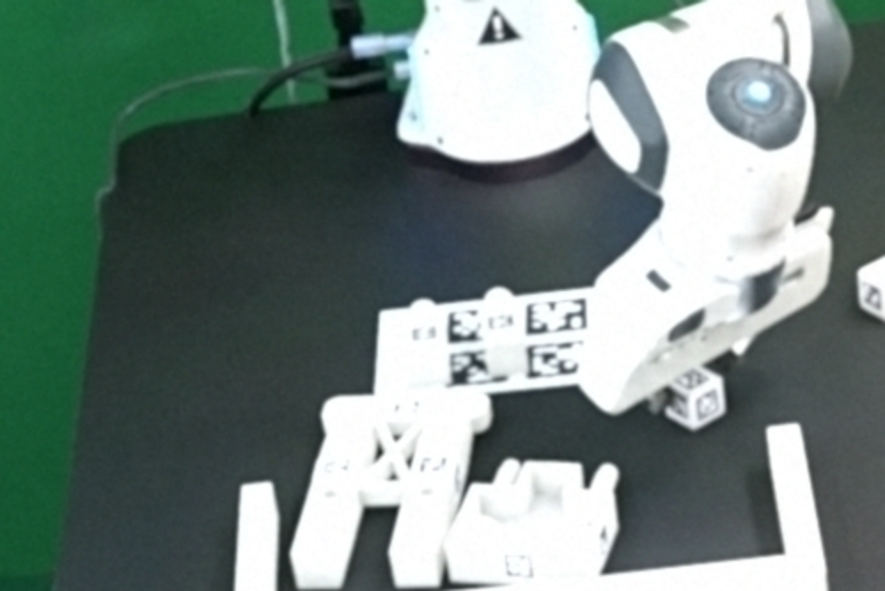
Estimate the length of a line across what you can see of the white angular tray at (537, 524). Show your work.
Actual span ≈ 11.1 cm
Edges: (456, 521), (617, 527)
Apparent span = √((617 − 456)² + (527 − 521)²) = 161 px
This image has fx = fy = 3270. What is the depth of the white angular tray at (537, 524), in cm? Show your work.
Distance from the camera = focal length × actual span / apparent span = 3270 × 11.1 / 161 = 225.4 cm
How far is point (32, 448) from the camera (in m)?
3.56
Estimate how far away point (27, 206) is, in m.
3.38
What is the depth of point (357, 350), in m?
2.54
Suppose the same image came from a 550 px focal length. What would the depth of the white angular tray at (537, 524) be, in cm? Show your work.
Distance from the camera = focal length × actual span / apparent span = 550 × 11.1 / 161 = 37.9 cm
